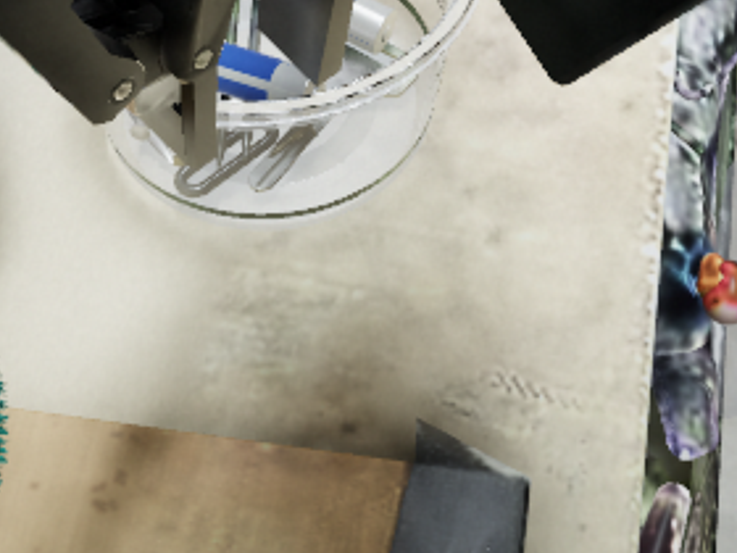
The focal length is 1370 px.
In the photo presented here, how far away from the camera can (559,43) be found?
11.1cm

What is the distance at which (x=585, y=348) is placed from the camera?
0.357 m

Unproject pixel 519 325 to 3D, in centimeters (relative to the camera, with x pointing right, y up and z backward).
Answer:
(4.0, -1.3, -36.1)

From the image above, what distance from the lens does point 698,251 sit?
0.542 m

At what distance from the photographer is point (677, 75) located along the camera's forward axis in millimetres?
559

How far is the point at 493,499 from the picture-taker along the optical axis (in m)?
0.315

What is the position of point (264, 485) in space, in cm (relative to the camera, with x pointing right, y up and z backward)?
(-2.4, -4.8, -31.6)

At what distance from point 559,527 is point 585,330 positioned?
2.19 inches

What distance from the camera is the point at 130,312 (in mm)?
362

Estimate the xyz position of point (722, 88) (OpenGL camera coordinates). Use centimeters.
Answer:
(14.4, 7.7, -56.7)

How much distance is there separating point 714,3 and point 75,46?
0.428 m

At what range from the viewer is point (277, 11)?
11.68 inches

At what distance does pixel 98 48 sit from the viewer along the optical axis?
22.0 cm

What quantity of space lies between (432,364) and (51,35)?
0.171m

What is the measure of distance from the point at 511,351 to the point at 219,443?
83 mm

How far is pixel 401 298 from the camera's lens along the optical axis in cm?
36.5
